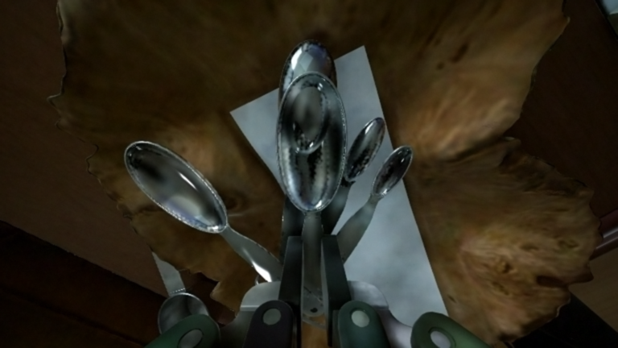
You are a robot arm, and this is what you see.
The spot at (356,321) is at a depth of 5 cm.
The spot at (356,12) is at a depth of 8 cm.
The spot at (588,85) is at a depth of 13 cm.
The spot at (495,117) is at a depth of 9 cm.
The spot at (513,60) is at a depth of 8 cm.
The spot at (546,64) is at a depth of 12 cm.
